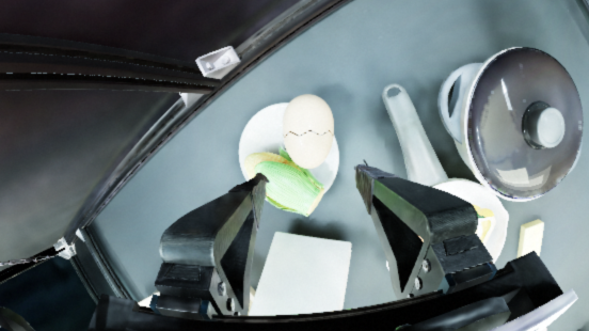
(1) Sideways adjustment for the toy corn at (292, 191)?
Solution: About 0.012 metres to the left, I think.
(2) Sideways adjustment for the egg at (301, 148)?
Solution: About 0.004 metres to the left, I think.
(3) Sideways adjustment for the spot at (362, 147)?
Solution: About 0.053 metres to the right, I think.
